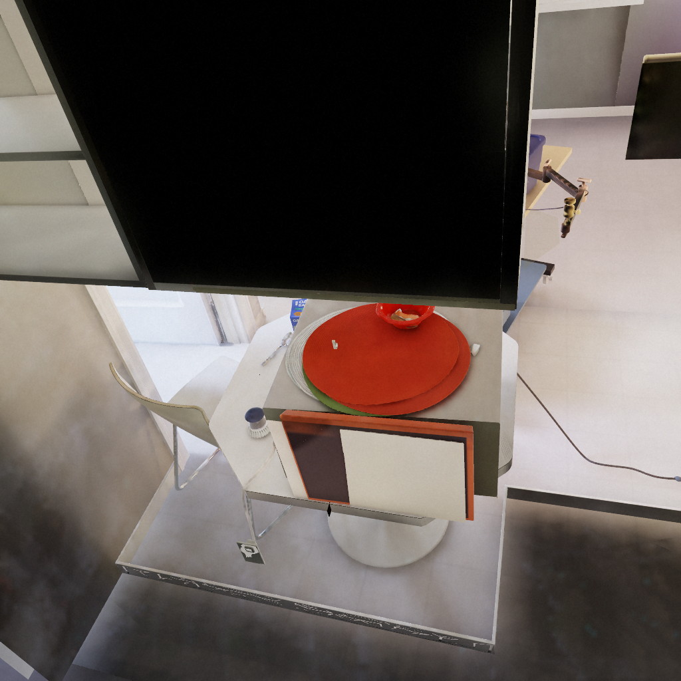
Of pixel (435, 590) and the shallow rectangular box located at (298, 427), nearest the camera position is the shallow rectangular box located at (298, 427).
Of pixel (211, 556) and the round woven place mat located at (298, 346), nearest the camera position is the round woven place mat located at (298, 346).
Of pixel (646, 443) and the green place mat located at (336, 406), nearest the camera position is the green place mat located at (336, 406).
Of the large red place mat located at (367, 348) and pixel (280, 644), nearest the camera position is the large red place mat located at (367, 348).
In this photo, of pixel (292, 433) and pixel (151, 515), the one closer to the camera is pixel (292, 433).
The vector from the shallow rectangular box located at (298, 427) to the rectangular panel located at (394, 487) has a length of 0.28 meters.
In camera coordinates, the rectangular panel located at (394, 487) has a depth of 1.42 meters.
